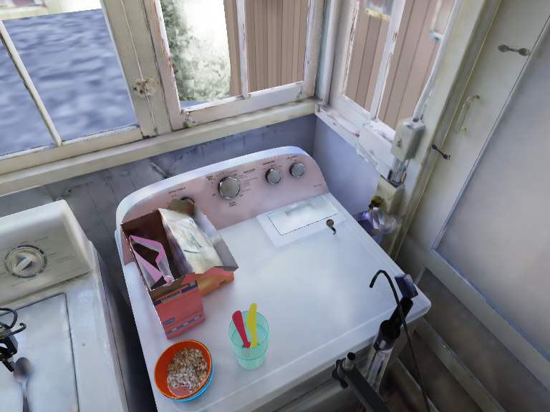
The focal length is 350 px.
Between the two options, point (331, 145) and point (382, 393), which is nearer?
point (331, 145)

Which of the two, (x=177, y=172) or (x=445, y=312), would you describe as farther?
(x=177, y=172)

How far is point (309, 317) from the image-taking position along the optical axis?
2.982 ft

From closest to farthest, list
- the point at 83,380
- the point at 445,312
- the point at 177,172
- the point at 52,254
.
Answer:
1. the point at 83,380
2. the point at 52,254
3. the point at 445,312
4. the point at 177,172

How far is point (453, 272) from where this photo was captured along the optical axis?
3.489 feet

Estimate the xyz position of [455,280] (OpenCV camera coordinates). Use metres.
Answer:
(0.553, 0.230, 1.070)

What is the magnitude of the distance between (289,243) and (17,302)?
76.0 cm

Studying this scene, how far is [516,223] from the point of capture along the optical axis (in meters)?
0.840

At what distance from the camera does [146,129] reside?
1.154 m

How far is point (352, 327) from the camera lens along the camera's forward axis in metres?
0.890

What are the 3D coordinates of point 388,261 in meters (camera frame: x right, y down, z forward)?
(0.337, 0.165, 1.035)

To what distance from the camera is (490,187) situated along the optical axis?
872 mm

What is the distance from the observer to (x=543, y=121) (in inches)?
28.12

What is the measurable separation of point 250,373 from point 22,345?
22.00 inches

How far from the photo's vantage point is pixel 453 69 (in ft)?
2.674

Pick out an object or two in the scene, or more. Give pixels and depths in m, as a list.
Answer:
- pink-edged plastic bag (155, 278): 0.744 m
- orange bowl (160, 380): 0.748 m
- silver metal spoon (26, 365): 0.799 m
- control dial (228, 189): 1.084 m

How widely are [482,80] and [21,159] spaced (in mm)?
1257

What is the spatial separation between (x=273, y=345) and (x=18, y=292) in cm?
68.2
